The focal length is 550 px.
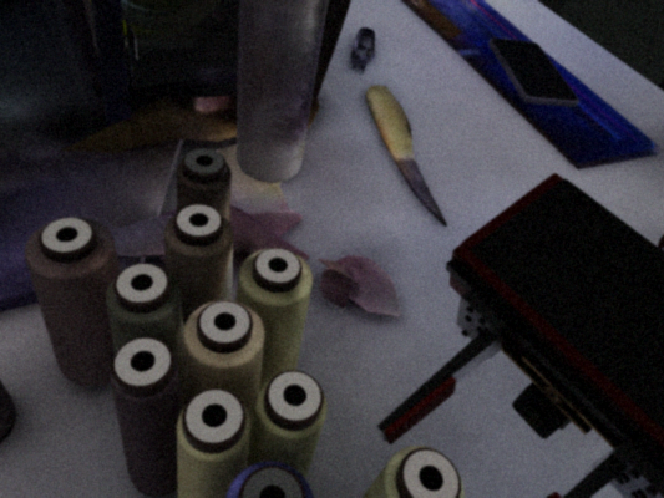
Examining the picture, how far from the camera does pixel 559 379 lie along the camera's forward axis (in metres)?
0.257

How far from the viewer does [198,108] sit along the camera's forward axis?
523 millimetres

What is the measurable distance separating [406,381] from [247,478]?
8.01 inches

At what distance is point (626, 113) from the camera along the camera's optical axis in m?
0.728

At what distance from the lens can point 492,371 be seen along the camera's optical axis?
0.420m

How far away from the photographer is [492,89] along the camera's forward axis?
71.4 centimetres

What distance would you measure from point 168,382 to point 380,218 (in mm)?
310

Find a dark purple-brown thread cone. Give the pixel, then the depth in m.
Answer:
(152,415), 0.245 m

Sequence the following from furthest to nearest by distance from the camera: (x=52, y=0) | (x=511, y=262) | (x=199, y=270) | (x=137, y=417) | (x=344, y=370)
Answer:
1. (x=52, y=0)
2. (x=344, y=370)
3. (x=199, y=270)
4. (x=511, y=262)
5. (x=137, y=417)

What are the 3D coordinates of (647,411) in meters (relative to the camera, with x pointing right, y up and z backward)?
(0.132, -0.068, -0.233)

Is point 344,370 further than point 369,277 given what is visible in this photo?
No

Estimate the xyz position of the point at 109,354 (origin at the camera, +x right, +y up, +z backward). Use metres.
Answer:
(-0.137, -0.065, -0.330)

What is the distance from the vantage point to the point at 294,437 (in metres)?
0.241

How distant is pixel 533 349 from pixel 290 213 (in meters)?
0.273

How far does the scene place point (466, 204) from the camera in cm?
54.8

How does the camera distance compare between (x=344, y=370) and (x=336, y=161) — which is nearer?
(x=344, y=370)

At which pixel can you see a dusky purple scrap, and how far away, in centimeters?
(334, 285), 42.2 centimeters

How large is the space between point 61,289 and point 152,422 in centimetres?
8.5

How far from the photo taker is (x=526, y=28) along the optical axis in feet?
2.830
